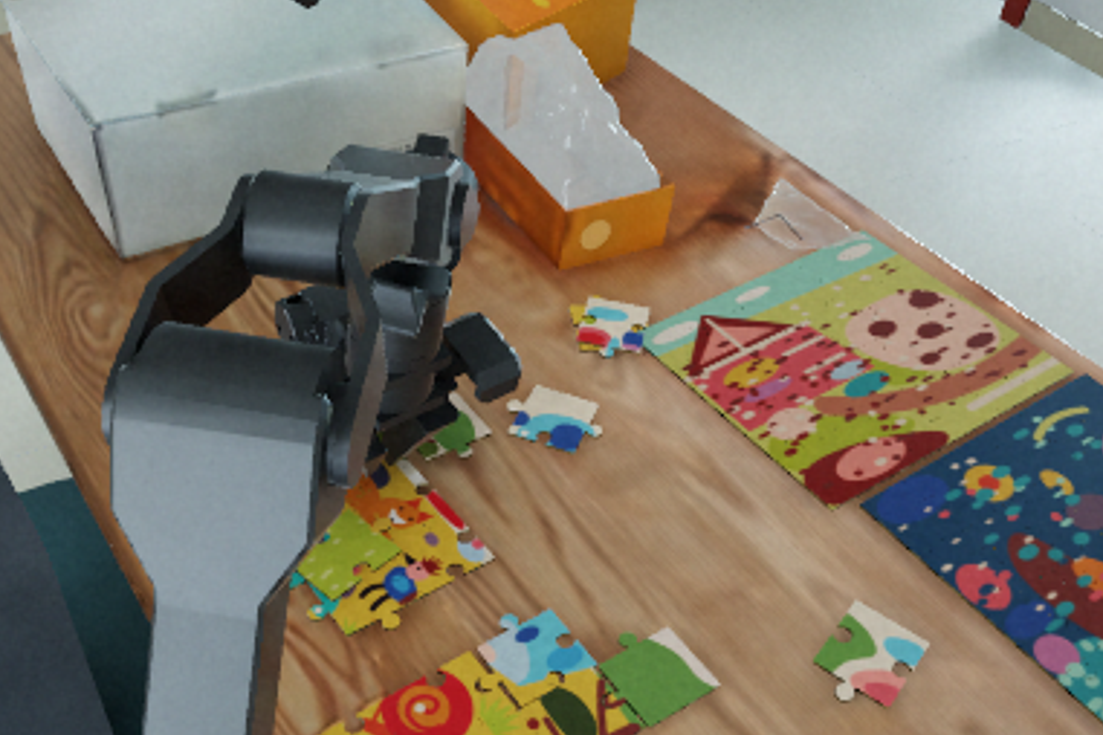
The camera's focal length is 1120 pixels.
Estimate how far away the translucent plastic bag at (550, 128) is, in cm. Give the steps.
Physical size ≈ 10.1 cm
Endpoints: (512, 154), (605, 92)
Size in pixels = √((605 − 512)² + (154 − 92)²) = 112 px
Distance from the camera = focal length × physical size ÷ size in pixels = 1120 × 10.1 ÷ 112 = 101.0 cm
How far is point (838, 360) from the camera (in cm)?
92.9
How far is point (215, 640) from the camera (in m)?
0.378
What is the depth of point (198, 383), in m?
0.353
